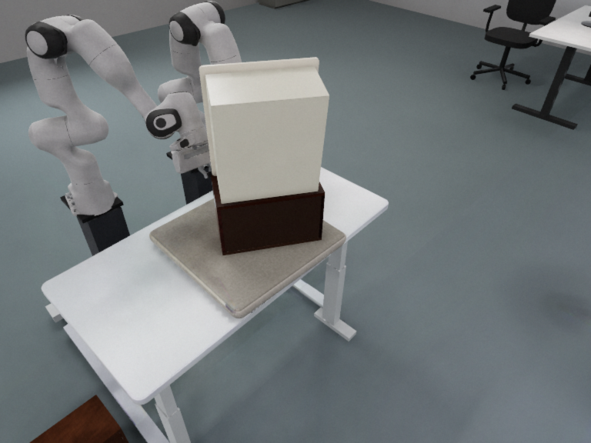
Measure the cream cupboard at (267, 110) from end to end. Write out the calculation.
Physical size ≈ 40.6 cm
Edges: (261, 60), (278, 196)
Size in the image = sqrt((278 - 261)^2 + (196 - 60)^2) = 137 px
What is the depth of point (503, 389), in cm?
209.8
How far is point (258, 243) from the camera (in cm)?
150.0
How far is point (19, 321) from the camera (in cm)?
236.5
